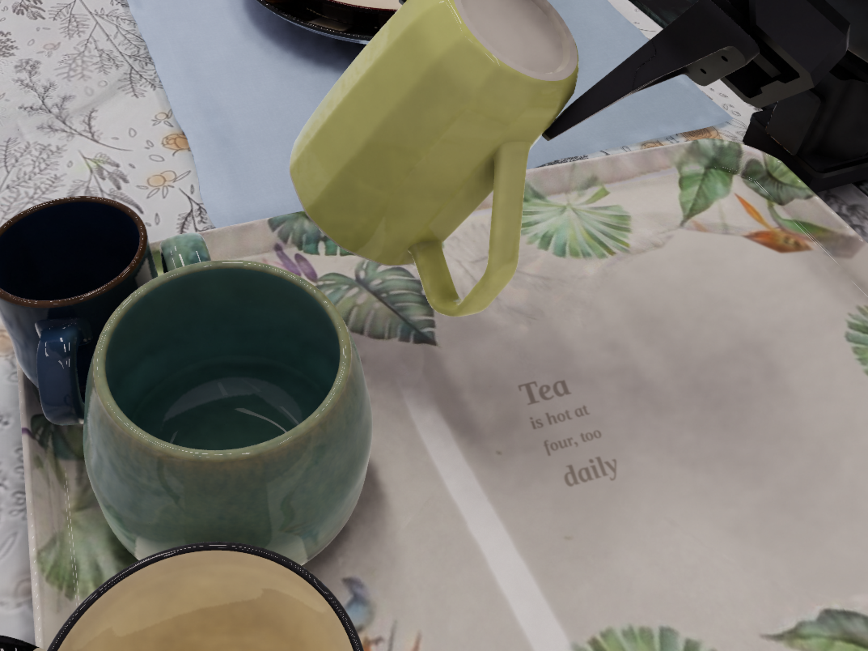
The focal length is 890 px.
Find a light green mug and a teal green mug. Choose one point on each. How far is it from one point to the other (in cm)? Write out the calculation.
Light green mug: pixel (377, 191), depth ≈ 35.5 cm
Teal green mug: pixel (229, 319), depth ≈ 38.4 cm
Offset across the image ≈ 8.4 cm
Depth offset = 38.4 - 35.5 = 2.9 cm
Distance = √(offset across the image² + depth offset²) = √(8.4² + 2.9²) = 8.9 cm
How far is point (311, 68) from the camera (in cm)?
62.1
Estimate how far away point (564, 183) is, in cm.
53.0
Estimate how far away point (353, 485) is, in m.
0.332
